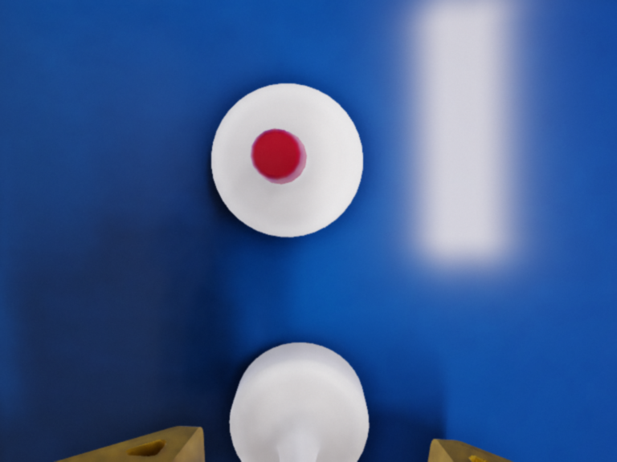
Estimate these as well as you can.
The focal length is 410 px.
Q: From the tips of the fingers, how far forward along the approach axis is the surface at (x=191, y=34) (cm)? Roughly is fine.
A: Depth-wise, along the approach, the surface at (x=191, y=34) lies in front of the fingers by 3 centimetres.
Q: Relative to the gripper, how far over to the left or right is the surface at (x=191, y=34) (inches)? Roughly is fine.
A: The lateral offset of the surface at (x=191, y=34) from the gripper fingertips is 1 inch to the left.
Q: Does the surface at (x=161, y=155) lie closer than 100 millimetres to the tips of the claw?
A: Yep.
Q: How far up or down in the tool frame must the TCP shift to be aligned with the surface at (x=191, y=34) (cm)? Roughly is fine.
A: For the arm to point straight at the surface at (x=191, y=34), its up/down shift in the gripper frame is 9 centimetres up.
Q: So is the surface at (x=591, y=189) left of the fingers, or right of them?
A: The surface at (x=591, y=189) lies to the gripper's right.
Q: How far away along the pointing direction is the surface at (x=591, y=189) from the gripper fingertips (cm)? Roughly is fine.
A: In the pointing direction, the distance still to close between the jaws and the surface at (x=591, y=189) is 3 centimetres.
